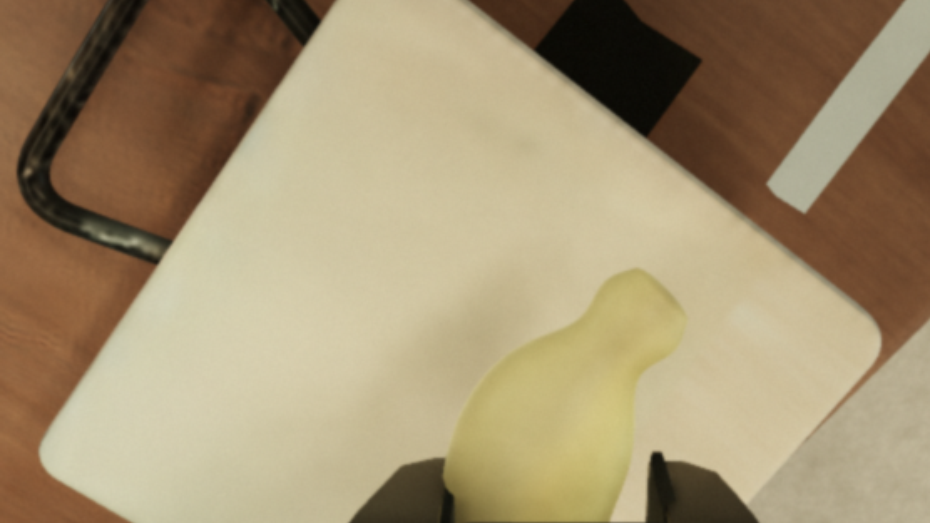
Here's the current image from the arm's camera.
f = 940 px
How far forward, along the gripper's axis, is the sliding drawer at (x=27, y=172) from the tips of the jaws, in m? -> Roughly 0.096 m
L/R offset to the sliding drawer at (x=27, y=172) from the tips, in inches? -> 5.6 in to the left
